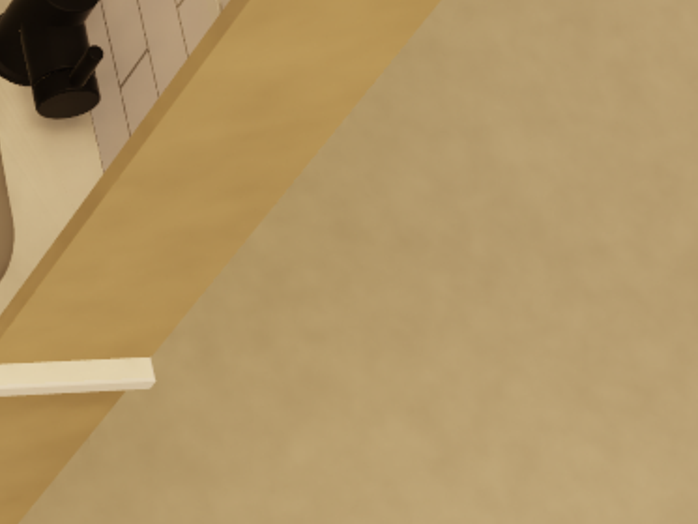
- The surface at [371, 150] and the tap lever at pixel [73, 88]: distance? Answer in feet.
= 3.1
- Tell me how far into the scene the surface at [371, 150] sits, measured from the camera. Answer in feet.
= 9.4
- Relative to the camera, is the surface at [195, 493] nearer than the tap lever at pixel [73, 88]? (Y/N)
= N
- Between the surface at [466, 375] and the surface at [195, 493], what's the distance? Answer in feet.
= 0.7
